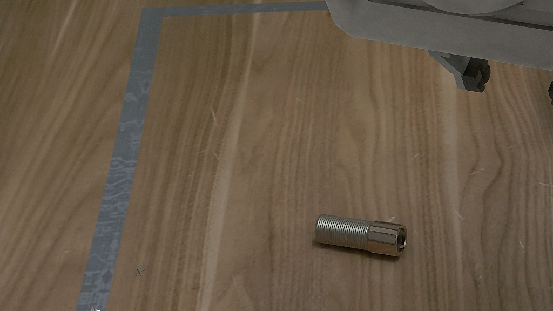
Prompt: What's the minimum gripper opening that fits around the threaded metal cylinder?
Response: It measures about 0.02 metres.

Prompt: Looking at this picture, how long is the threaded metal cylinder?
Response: Probably 0.07 metres.

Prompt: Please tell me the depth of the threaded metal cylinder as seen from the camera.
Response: Around 1.36 metres.

